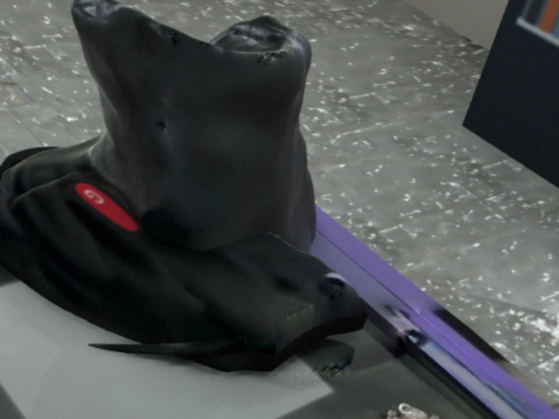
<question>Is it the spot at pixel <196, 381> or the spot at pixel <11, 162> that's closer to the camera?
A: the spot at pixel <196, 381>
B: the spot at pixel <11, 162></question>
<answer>A: the spot at pixel <196, 381></answer>
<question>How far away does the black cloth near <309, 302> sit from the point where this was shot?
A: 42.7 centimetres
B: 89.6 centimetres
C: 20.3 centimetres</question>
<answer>B: 89.6 centimetres</answer>
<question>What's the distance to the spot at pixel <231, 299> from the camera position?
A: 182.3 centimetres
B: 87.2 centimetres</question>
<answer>B: 87.2 centimetres</answer>
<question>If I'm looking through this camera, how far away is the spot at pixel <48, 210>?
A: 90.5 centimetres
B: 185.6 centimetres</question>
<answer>A: 90.5 centimetres</answer>
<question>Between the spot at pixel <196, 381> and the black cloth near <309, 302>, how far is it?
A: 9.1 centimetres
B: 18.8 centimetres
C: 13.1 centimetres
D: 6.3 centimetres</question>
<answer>C: 13.1 centimetres</answer>
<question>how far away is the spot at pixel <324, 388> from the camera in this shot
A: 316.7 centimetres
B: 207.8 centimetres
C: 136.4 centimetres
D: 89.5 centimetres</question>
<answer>D: 89.5 centimetres</answer>
